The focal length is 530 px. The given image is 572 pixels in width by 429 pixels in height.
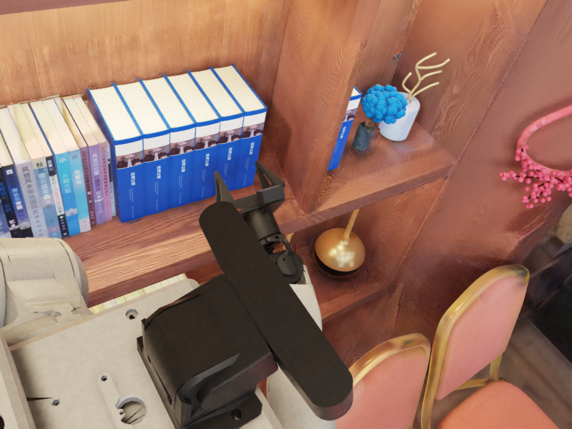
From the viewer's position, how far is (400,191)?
4.314 ft

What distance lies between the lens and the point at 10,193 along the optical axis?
0.86 m

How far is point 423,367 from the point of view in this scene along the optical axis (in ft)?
4.66

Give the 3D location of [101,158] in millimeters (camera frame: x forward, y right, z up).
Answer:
(923, -318, 97)

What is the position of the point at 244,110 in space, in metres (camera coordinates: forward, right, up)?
(1.010, -0.079, 0.197)

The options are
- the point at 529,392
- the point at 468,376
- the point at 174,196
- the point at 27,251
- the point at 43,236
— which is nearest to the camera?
the point at 27,251

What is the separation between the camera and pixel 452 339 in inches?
58.60

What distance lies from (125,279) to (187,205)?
0.21 metres

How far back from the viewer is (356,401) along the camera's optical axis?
1.27 meters

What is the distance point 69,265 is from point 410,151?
99.4 cm

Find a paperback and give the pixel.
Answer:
[32,151]

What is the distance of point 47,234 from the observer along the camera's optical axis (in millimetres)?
975

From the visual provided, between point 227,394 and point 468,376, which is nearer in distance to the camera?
point 227,394

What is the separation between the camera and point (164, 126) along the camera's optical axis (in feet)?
3.10

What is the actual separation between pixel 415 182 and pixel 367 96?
0.900ft

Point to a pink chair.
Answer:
(484, 305)

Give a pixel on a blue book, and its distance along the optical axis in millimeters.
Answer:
(222, 95), 1032 millimeters

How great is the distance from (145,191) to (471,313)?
970mm

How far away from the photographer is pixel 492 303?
155.2 centimetres

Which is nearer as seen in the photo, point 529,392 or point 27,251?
point 27,251
